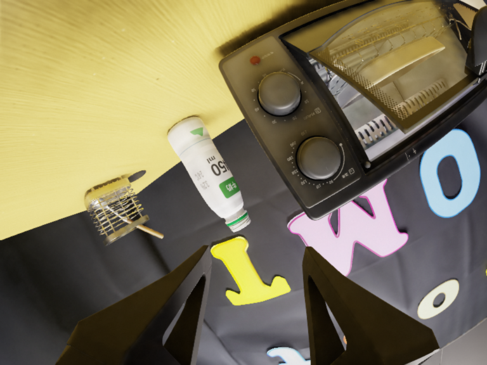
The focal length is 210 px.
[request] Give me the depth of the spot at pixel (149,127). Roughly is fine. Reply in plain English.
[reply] Maybe 27cm.
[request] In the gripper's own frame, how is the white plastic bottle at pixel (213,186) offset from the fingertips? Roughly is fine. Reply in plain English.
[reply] It's 6cm left, 6cm down and 20cm forward in the gripper's frame.
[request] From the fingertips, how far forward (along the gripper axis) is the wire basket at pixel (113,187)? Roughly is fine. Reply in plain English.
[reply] About 22cm, forward only.
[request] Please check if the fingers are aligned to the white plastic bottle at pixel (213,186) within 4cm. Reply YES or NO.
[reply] NO
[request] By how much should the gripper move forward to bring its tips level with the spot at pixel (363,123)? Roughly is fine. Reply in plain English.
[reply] I'd say 33cm.
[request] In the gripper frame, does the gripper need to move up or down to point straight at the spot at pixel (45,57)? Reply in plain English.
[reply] In gripper coordinates, the vertical direction toward the spot at pixel (45,57) is up.
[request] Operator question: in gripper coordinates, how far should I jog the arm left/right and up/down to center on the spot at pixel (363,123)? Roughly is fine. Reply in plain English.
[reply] In the tool frame, pointing the fingers straight at the spot at pixel (363,123) calls for a shift of 22cm right and 3cm up.
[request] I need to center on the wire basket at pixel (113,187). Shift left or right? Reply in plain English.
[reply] Should be left.
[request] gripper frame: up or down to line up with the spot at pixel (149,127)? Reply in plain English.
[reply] To aim directly at the spot at pixel (149,127), the end effector must shift, in its own frame, up.
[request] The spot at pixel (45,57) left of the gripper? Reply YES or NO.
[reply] YES
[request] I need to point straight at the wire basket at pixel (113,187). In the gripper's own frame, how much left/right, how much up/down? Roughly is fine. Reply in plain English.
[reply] The alignment correction needed for the wire basket at pixel (113,187) in the gripper's frame is 27cm left and 8cm down.
